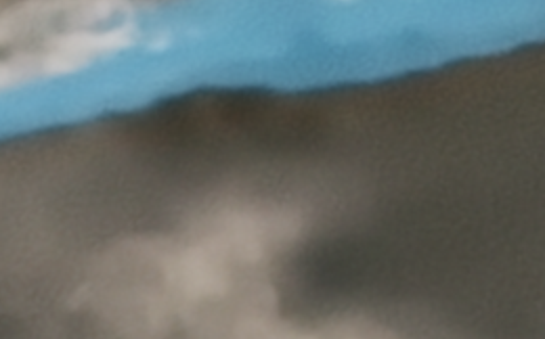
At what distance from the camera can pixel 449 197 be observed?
0.125 metres

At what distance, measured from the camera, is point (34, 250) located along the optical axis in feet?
0.435

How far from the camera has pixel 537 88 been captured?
0.134 meters

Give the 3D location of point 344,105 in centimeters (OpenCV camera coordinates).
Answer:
(1.6, -1.3, 13.8)

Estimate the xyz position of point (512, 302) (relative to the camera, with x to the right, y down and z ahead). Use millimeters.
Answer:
(47, 26, 113)

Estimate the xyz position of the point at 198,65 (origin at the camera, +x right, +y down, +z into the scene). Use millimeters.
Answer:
(-16, -22, 148)

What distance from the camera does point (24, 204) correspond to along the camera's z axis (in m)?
0.138

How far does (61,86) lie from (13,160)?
20mm

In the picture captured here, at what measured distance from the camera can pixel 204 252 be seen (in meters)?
0.127

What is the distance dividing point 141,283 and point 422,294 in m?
0.056

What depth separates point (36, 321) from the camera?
0.126 metres

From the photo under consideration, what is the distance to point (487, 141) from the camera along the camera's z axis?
130mm

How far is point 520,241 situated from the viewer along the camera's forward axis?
118 mm

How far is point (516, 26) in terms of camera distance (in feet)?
0.465
